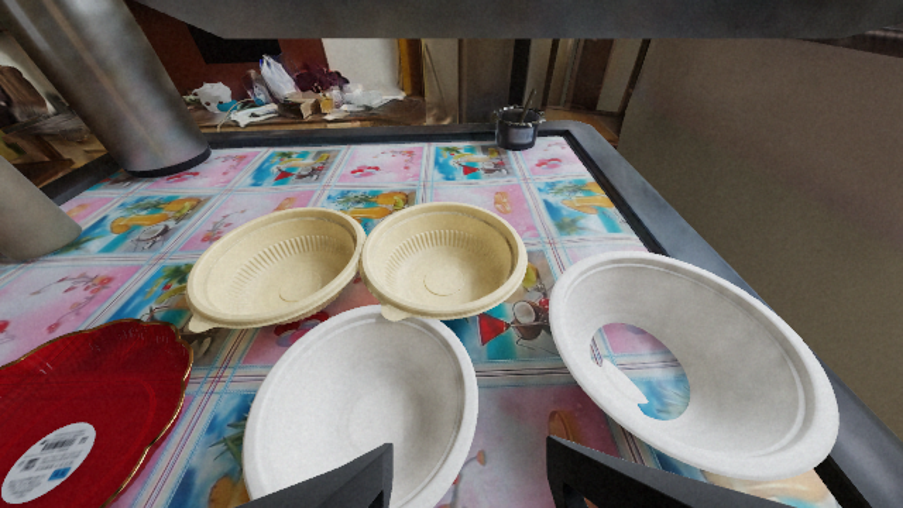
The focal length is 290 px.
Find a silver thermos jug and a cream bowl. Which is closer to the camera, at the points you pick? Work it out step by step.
Silver thermos jug: at (69, 48), depth ≈ 36.5 cm
Cream bowl: at (251, 270), depth ≈ 30.4 cm
Compare the depths: 30.4 < 36.5
Answer: cream bowl
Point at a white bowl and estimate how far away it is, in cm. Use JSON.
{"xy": [731, 360], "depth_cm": 21.1}
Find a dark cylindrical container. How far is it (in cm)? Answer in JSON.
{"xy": [518, 140], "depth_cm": 51.3}
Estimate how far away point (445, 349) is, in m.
0.205
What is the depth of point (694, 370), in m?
0.225
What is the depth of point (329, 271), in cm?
31.6
